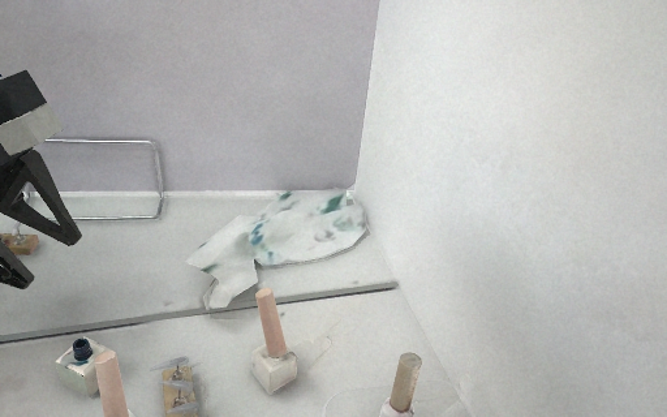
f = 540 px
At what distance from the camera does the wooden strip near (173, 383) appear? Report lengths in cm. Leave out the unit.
40.7
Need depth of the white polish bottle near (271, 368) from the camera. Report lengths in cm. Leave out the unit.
43.0
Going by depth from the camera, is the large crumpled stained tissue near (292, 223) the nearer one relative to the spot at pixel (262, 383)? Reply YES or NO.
NO.
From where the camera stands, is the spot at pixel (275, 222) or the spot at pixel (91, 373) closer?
spot at pixel (91, 373)
